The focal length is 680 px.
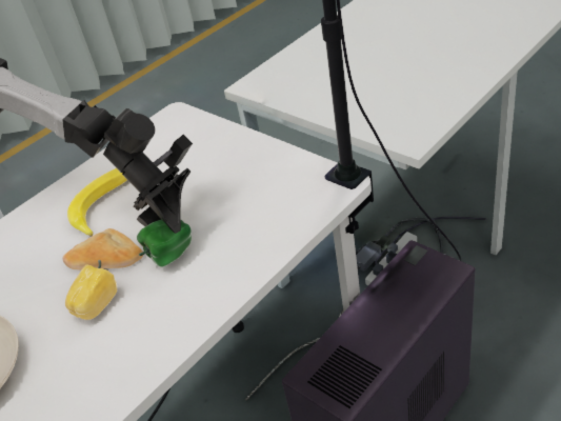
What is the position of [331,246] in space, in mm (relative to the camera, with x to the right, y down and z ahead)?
(176, 127, 2383)

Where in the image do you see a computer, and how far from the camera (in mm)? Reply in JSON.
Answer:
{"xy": [363, 375], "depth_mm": 1409}

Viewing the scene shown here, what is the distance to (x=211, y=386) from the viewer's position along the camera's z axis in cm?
202.1

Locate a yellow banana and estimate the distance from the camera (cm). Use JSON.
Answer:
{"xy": [101, 188], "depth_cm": 143.3}

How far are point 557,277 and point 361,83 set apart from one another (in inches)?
36.87

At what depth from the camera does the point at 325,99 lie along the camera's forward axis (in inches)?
67.16

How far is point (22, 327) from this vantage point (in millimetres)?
1199

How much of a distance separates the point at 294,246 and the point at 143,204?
0.283 meters

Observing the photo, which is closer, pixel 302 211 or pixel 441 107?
pixel 302 211

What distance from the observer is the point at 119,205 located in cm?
141.6

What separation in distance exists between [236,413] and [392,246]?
0.748 metres

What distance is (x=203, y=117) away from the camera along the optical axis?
162.3 cm

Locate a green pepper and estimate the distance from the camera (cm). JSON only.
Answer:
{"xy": [158, 233], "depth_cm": 123.7}

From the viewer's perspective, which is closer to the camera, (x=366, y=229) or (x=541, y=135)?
(x=366, y=229)

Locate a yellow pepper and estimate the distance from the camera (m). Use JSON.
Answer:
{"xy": [88, 302], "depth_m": 1.163}

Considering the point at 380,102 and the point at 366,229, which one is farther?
the point at 366,229

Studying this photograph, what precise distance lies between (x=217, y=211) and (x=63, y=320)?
1.158ft

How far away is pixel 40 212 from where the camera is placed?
4.725 feet

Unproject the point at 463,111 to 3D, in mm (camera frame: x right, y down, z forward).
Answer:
(426, -231, 1582)

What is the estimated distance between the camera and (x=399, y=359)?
142.4cm

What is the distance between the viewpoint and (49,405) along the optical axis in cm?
106.6
